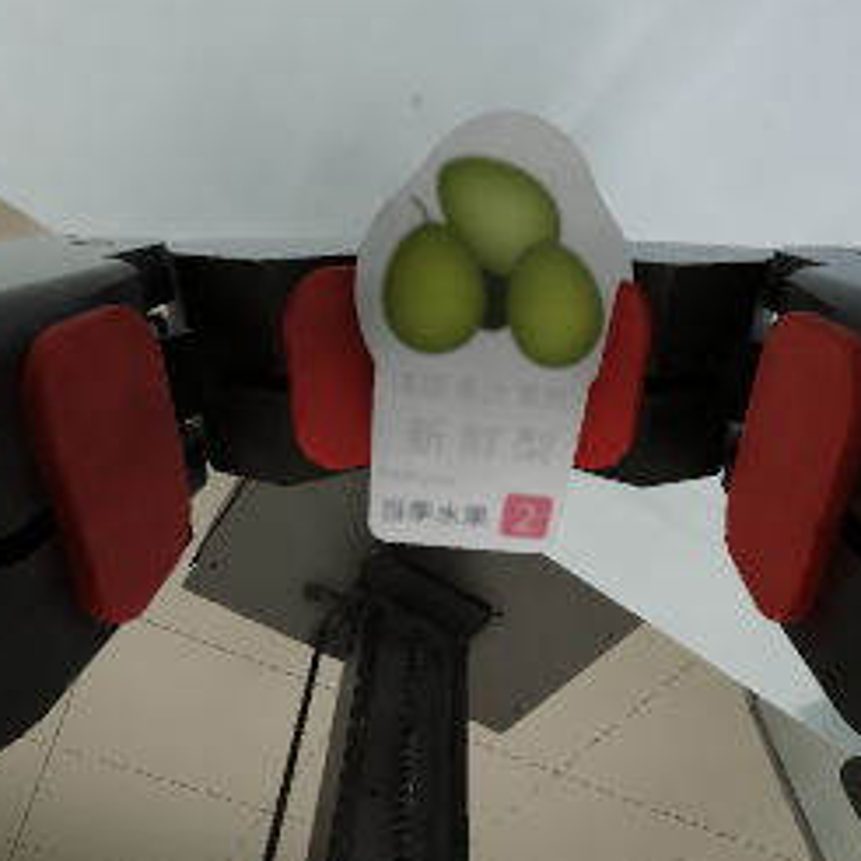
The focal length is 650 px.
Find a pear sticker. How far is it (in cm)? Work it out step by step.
Location: (537, 236)
Edge pixels: (471, 548), (508, 108)
Span in pixels = sqrt((508 - 471)^2 + (548 - 108)^2) = 442 px
Actual span: about 7.4 cm
Depth = focal length * actual span / span in pixels = 650 * 7.4 / 442 = 10.9 cm
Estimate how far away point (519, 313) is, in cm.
10.5
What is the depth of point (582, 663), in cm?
89.4
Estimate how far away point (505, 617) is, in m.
0.844
